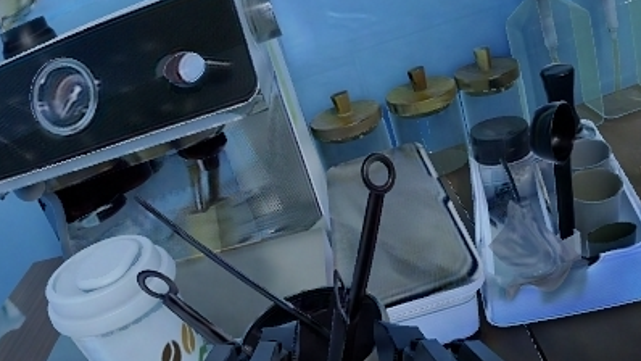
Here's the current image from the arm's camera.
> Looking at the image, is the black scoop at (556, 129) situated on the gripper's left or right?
Right
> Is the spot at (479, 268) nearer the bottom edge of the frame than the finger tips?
No
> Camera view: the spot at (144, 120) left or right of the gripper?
Left
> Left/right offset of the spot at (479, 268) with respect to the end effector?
Right 114 mm
